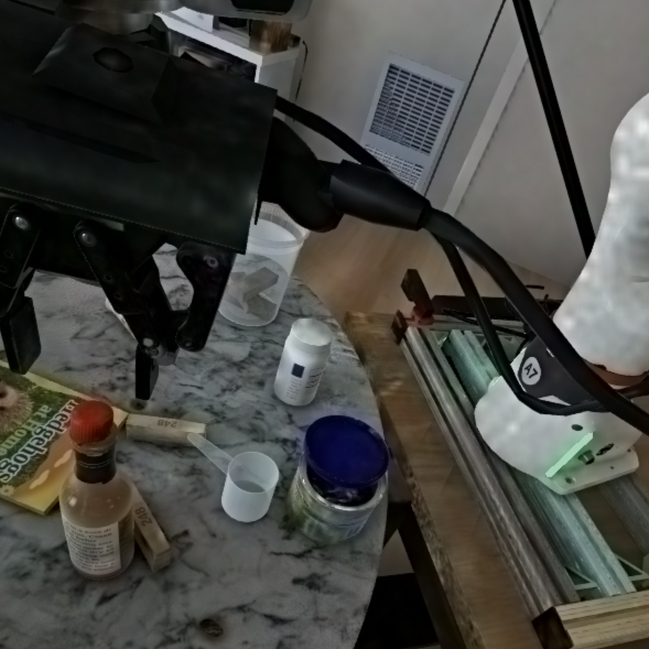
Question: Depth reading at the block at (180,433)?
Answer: Approx. 498 millimetres.

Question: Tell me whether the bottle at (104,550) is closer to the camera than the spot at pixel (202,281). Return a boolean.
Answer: False

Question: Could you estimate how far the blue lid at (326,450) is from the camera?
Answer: Approx. 475 millimetres.

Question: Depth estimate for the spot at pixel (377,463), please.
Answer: Approx. 478 millimetres.

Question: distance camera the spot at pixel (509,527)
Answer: Approx. 526 millimetres.

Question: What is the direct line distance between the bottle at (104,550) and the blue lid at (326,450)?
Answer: Approx. 208 millimetres.

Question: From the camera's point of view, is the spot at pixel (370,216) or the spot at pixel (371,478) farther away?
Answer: The spot at pixel (371,478).

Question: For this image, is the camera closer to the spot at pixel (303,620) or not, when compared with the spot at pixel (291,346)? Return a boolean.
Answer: True

